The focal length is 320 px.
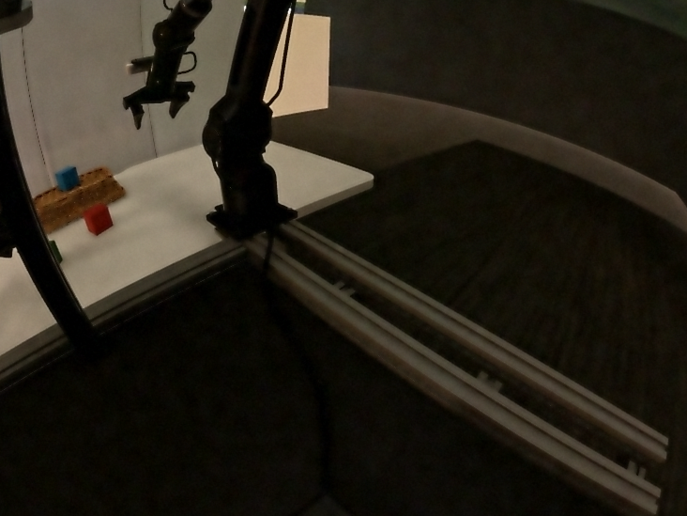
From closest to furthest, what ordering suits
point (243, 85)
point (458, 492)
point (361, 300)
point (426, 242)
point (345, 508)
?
point (345, 508), point (458, 492), point (243, 85), point (361, 300), point (426, 242)

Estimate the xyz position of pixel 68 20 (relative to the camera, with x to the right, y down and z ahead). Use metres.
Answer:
(-0.826, -0.718, 0.523)

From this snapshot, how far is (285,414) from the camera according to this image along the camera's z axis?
0.894 feet

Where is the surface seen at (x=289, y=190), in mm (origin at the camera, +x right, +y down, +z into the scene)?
(-128, -160, 746)

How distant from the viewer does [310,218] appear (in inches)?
85.69

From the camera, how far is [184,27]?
15.29 inches

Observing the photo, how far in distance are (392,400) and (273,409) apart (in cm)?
11.4

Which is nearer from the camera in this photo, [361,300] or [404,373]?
[404,373]

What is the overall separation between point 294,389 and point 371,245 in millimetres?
1661

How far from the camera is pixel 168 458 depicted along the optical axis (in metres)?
0.219

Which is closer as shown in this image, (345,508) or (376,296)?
(345,508)

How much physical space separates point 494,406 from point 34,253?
18.01 inches

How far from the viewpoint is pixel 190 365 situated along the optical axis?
307 millimetres

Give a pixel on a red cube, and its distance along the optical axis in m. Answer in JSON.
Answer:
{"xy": [99, 223], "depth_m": 0.563}

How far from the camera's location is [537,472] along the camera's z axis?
21.4 centimetres

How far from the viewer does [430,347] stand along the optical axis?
1.311 metres

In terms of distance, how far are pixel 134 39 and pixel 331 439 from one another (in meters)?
1.189

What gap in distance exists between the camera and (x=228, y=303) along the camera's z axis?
1.274 feet
